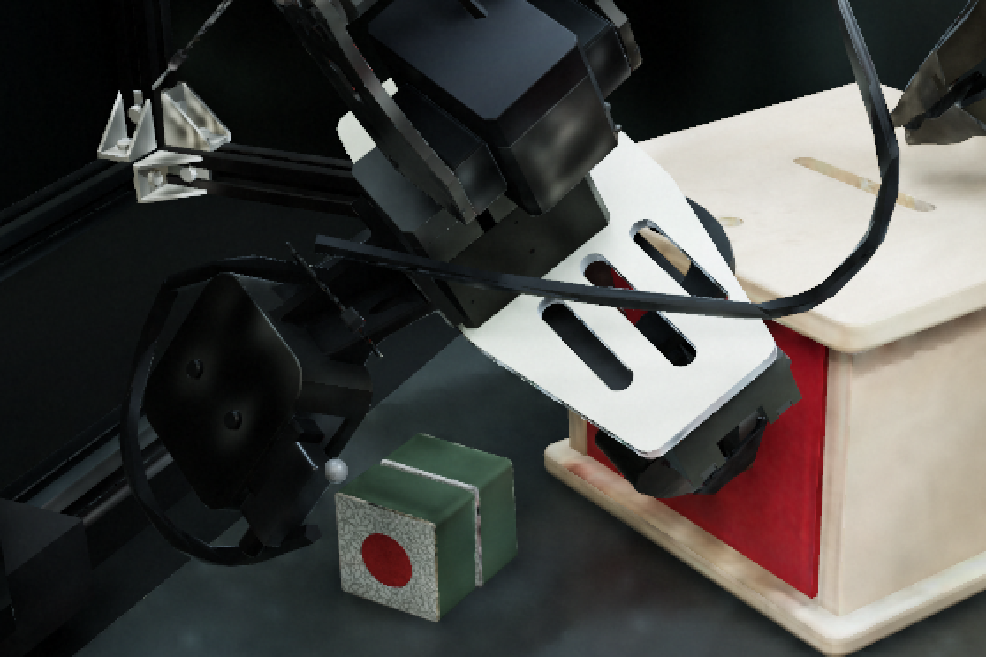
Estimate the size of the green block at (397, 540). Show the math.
Physical size ≈ 4.4 cm
Edges: (337, 522), (475, 563)
Size in the image = √((475 - 337)² + (563 - 522)²) = 144 px
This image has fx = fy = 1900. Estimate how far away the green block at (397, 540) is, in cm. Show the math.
Depth = focal length × physical size / size in the image = 1900 × 4.4 / 144 = 58.1 cm
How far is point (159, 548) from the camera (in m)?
0.63
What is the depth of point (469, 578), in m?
0.59
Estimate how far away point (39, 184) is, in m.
0.87
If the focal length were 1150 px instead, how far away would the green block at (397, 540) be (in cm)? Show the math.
Depth = focal length × physical size / size in the image = 1150 × 4.4 / 144 = 35.1 cm
